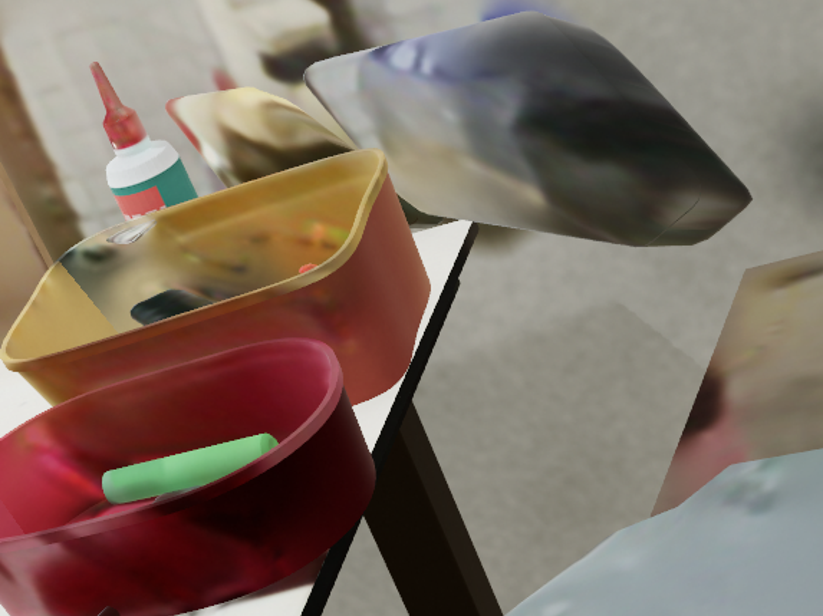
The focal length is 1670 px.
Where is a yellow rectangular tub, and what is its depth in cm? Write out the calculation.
Position in the image: (246, 252)
Opposite edges: (25, 380), (420, 256)
Apparent span = sqrt((420 - 25)^2 + (380 - 256)^2) = 414 px
True span ≈ 19.8 cm
Distance from the camera = focal length * true span / apparent span = 1670 * 19.8 / 414 = 79.9 cm
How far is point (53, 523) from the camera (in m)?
0.756
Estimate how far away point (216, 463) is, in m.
0.731
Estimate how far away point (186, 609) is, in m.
0.659
